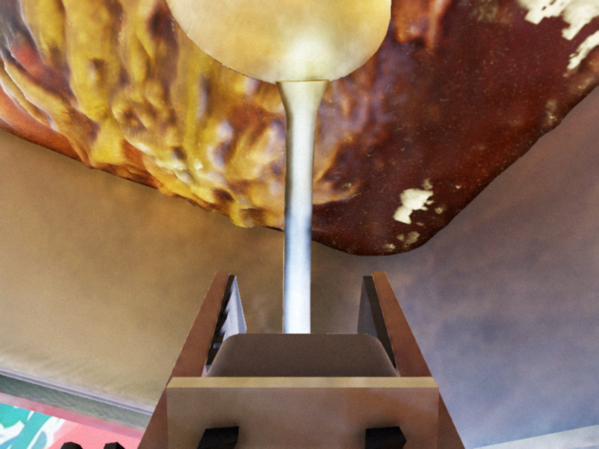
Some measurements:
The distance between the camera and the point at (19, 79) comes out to 0.166 m.
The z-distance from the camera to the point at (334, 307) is 0.222 m.
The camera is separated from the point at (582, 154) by 0.135 m.
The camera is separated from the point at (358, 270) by 0.238 m.
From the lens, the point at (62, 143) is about 0.209 m away.
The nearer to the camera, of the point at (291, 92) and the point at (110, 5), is the point at (291, 92).
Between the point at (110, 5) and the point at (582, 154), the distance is 0.183 m.
